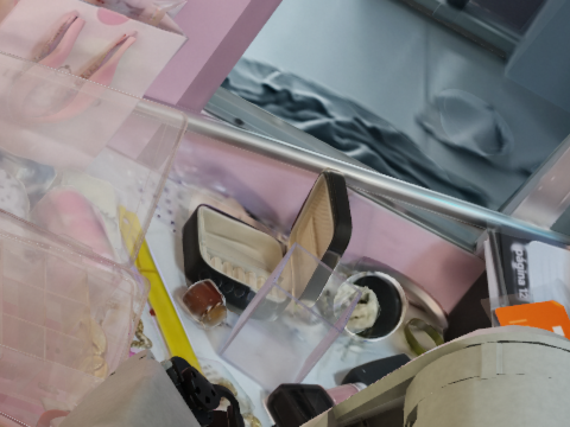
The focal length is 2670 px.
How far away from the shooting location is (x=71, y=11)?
2339 millimetres

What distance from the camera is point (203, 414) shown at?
2.122m

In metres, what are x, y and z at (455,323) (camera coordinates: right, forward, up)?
(0.168, 2.637, -0.109)

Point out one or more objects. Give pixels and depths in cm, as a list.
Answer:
- clear acrylic container (272, 336): 240.9 cm

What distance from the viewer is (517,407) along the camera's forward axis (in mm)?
1414

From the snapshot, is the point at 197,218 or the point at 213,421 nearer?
the point at 213,421

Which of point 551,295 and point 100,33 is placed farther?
point 551,295

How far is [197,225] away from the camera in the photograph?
2509 mm

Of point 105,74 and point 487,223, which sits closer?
point 105,74

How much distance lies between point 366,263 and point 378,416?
109.8 cm

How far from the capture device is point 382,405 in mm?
1516

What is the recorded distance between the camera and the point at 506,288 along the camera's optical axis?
2502 mm

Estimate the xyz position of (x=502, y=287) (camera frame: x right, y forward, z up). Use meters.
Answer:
(0.205, 2.509, -0.070)

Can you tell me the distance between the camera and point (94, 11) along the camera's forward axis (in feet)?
7.678

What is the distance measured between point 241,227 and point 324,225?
0.099 meters

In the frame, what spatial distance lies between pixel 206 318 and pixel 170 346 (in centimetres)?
6.0

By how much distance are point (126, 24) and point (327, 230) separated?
28.9 cm

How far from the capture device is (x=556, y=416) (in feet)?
4.642
